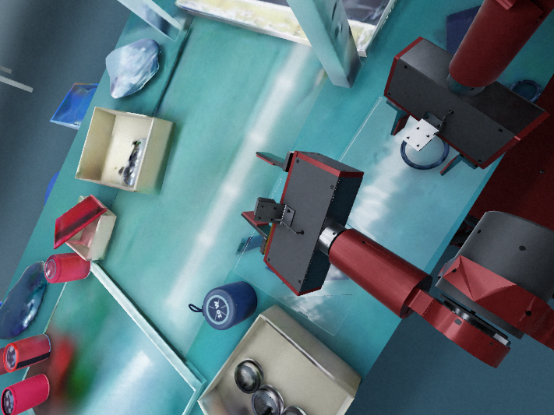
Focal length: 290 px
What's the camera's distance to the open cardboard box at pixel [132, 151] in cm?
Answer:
76.8 centimeters
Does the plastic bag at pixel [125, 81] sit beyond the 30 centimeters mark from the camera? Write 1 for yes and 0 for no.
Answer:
1
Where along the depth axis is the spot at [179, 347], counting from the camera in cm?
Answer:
67.8 centimeters
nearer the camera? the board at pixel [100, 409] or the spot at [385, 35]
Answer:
the spot at [385, 35]
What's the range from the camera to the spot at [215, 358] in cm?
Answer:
63.6 centimeters
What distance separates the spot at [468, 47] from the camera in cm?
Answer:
27.8 centimeters
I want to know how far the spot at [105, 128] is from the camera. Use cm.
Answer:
79.4 centimeters
